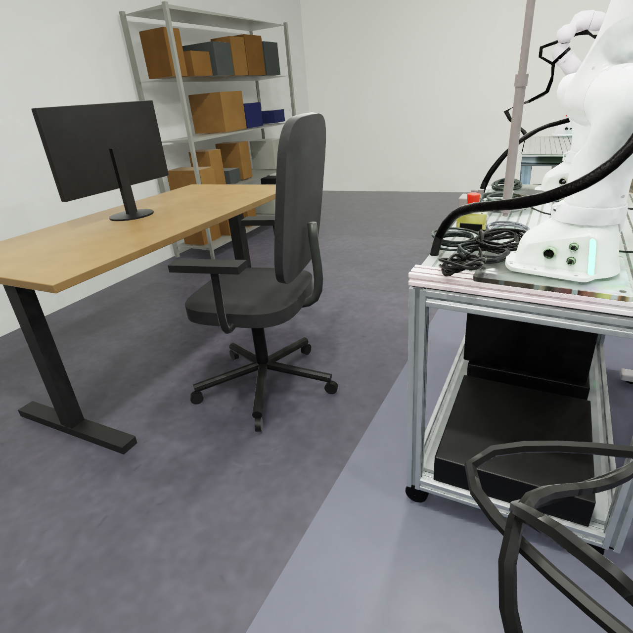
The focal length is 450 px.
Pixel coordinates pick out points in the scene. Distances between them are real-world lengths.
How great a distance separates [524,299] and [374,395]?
106.3 centimetres

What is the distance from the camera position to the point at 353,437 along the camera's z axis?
5.592ft

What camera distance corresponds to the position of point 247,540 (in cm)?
134.3

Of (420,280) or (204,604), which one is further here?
(204,604)

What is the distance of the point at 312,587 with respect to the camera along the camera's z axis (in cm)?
119.7

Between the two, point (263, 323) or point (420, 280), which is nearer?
point (420, 280)

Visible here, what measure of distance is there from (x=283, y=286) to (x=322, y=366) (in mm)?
511

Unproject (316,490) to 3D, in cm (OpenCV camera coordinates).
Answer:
(-0.1, 57.4, 149.1)

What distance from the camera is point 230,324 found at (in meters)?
1.653

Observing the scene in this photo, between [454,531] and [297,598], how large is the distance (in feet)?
1.580

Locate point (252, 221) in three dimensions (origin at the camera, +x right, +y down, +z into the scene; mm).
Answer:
(-284, -419, 2000)

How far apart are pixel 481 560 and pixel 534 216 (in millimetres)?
1028

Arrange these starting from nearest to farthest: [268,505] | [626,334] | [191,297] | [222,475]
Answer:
[626,334] → [268,505] → [222,475] → [191,297]

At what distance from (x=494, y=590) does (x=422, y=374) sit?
58.2 cm

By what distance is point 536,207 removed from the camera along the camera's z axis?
1.532m

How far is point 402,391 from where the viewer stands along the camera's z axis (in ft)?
6.343

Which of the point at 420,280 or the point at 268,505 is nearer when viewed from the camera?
the point at 420,280

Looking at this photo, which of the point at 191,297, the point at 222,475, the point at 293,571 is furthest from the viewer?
the point at 191,297

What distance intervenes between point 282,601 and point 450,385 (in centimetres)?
95.5

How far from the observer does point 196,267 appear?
1490mm

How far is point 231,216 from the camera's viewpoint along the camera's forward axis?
6.679 feet

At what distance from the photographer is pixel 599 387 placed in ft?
5.409

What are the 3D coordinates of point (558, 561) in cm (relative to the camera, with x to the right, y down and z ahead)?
(64.6, 65.4, 120.6)
